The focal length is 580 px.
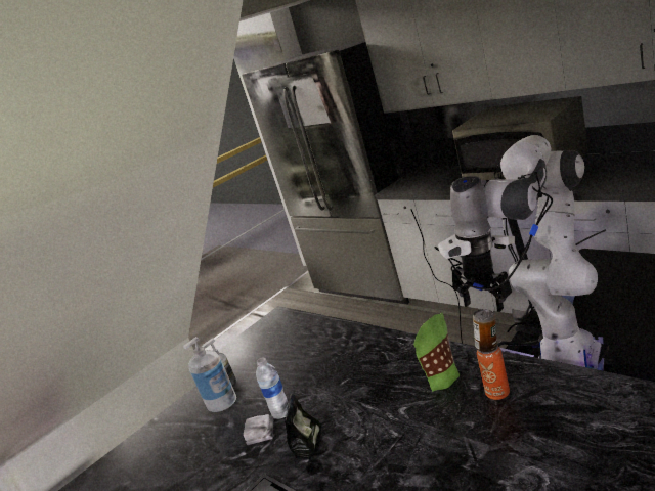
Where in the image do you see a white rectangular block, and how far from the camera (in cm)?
(260, 432), 173.1 cm

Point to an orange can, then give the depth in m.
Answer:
(489,359), 1.548 m

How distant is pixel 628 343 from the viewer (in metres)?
2.027

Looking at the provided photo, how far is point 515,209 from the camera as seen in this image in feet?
4.579

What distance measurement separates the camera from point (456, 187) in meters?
1.398

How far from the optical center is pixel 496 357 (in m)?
1.548

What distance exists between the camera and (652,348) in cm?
197.2

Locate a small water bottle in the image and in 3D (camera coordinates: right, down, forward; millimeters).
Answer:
(266, 381), at (-182, 406, 1746)

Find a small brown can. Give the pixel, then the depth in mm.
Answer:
(488, 327), 1517 mm

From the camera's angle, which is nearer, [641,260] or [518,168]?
[518,168]

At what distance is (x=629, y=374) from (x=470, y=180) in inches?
38.81

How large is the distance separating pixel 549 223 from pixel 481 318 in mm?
454

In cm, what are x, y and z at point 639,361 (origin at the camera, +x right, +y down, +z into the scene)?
(103.2, 38.5, 193.2)

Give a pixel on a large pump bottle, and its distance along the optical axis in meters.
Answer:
(219, 384), 1.901 meters

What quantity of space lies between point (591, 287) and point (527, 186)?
0.498 m

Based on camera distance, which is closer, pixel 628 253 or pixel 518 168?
pixel 518 168

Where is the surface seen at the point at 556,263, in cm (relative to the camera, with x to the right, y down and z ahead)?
(68.4, 5.4, 174.4)

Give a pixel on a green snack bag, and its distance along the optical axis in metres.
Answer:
(442, 366), 1.692 metres

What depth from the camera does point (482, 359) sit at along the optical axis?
5.114 ft

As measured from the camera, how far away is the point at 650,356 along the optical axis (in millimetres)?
1939

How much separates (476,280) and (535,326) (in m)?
0.895

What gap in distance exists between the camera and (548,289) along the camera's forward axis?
176.2 cm

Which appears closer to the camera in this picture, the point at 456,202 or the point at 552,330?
the point at 456,202
